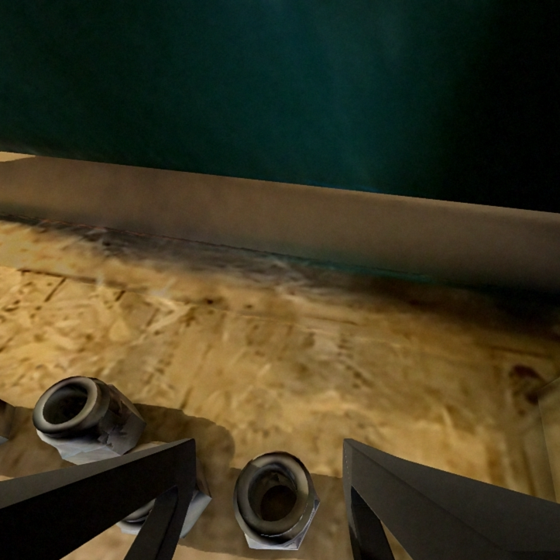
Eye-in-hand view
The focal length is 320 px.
left or right to line up w/ the spot at pixel <231, 176>?
With respect to the fingers, the spot at pixel <231, 176> is located on the left.

Please check if the fingers are aligned to the spot at pixel <97, 159> within 5 centimetres.
No.

For the tool to point directly at the spot at pixel <231, 176>, does it move up or down in the camera picture?
From the wrist cam's viewpoint, getting the tool on the spot at pixel <231, 176> means going up.

Ignoring left-right and up-down, how far ahead of the fingers along the gripper's axis is the spot at pixel <97, 159> in centimeters?
Only counting the approach direction, the spot at pixel <97, 159> is forward of the fingertip plane by 1.4 centimetres.

Looking at this photo, what's the depth of the spot at pixel <231, 176> in centimeters?
Along the camera's viewing axis, the spot at pixel <231, 176> is 9.9 centimetres out.

